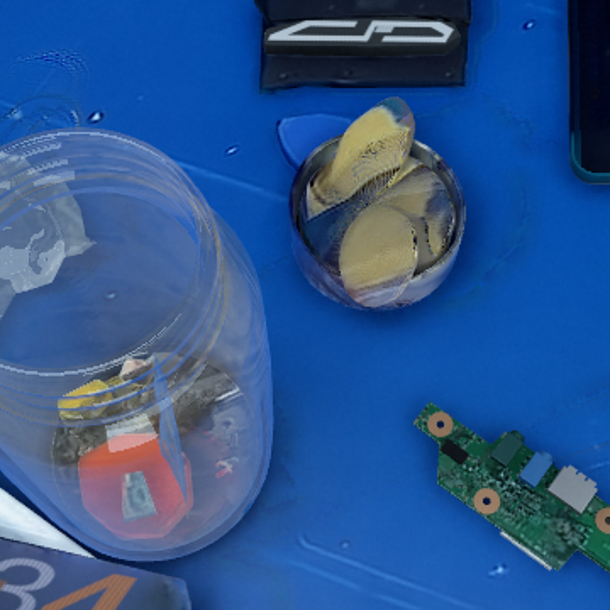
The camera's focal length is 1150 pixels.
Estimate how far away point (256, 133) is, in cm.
42.7
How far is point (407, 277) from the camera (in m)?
0.375
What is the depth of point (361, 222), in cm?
38.1
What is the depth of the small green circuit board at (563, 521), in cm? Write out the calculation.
Real size: about 3.1 cm
Edge pixels: (536, 560), (593, 481)
Apparent size = sqrt((593 - 536)^2 + (560 - 481)^2) = 97 px
Depth = focal length * real size / apparent size = 1150 * 3.1 / 97 = 36.8 cm
